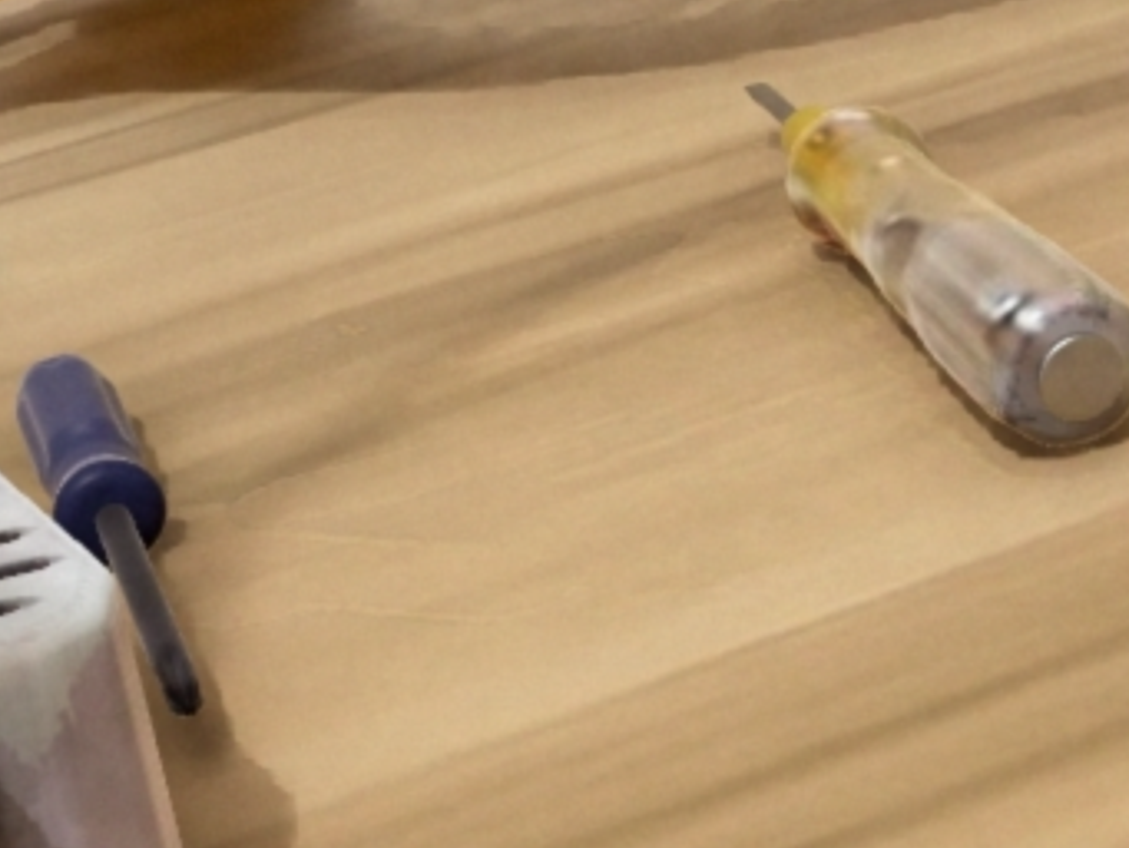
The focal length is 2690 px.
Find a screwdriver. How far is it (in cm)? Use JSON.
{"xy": [938, 230], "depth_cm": 25.3}
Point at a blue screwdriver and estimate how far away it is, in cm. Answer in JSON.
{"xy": [120, 521], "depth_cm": 24.6}
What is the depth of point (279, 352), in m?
0.300
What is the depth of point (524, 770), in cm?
20.2
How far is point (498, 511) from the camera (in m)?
0.248
